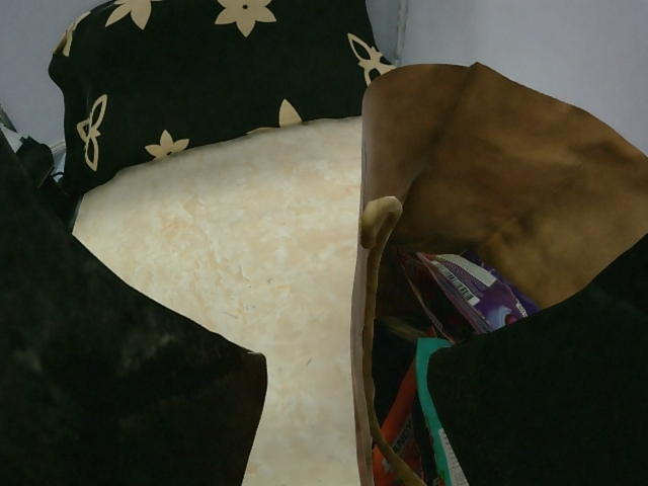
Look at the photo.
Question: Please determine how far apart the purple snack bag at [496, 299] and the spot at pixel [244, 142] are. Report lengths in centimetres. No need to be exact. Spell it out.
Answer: forty-six centimetres

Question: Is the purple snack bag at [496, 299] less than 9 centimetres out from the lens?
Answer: no

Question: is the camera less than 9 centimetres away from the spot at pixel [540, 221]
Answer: no

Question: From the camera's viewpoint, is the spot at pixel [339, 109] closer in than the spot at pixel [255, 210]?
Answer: no

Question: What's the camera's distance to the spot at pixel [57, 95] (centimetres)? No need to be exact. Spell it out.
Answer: forty-eight centimetres

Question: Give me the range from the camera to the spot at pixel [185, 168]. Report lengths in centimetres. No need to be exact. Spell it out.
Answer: forty-seven centimetres

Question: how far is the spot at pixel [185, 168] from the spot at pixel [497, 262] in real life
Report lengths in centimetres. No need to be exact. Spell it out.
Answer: forty-seven centimetres

